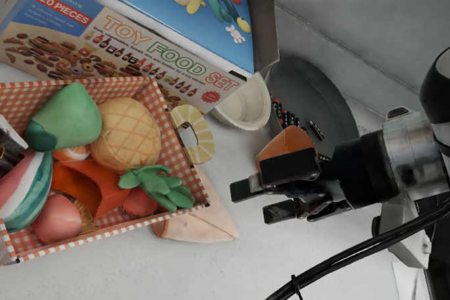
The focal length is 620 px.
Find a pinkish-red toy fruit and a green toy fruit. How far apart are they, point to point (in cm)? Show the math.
Pinkish-red toy fruit: at (50, 220), depth ~ 64.8 cm
Green toy fruit: at (74, 107), depth ~ 65.3 cm
Difference in the image plane ~ 12.1 cm
Depth difference = 65.3 - 64.8 = 0.5 cm
Total distance = sqrt(difference in the image plane**2 + depth difference**2) = sqrt(12.1**2 + 0.5**2) = 12.1 cm
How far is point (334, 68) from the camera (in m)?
1.240
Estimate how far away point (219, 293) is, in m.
0.838
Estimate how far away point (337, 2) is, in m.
1.095
